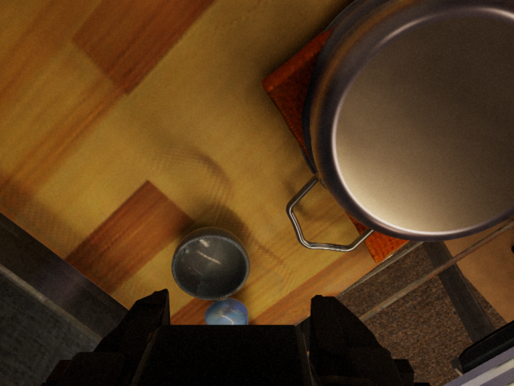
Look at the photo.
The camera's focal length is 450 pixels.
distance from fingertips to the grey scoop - 2.6 inches
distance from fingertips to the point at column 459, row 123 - 3.9 inches
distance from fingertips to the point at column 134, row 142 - 3.6 inches
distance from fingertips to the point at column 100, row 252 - 3.9 inches
